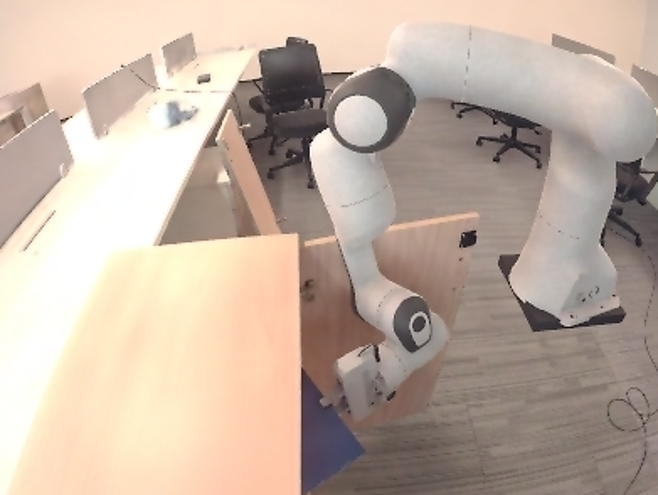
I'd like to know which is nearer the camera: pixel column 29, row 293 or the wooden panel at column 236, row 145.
Pixel column 29, row 293.
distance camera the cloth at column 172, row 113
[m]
1.93 m.
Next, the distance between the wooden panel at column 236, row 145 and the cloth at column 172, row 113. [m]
0.45 m.
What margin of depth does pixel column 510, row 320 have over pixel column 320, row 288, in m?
0.91 m.
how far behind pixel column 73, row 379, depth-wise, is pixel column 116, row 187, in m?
0.90 m.
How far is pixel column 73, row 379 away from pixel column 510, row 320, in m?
1.81 m.
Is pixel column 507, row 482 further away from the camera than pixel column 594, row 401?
No.
